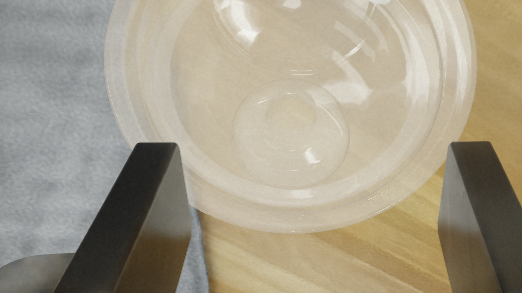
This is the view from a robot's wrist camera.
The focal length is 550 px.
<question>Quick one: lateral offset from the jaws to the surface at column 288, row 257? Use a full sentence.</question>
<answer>The TCP must translate sideways to align with the surface at column 288, row 257, by 16 mm left.</answer>
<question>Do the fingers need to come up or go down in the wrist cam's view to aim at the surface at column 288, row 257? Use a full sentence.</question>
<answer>In this camera frame, the fingers aim at the surface at column 288, row 257 once they move down.</answer>
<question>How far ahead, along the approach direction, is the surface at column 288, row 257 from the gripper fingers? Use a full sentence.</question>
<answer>The along-axis distance from the fingertips to the surface at column 288, row 257 works out to 139 mm.</answer>
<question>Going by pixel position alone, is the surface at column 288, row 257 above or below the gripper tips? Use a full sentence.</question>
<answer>The surface at column 288, row 257 appears below the gripper tips in the image.</answer>
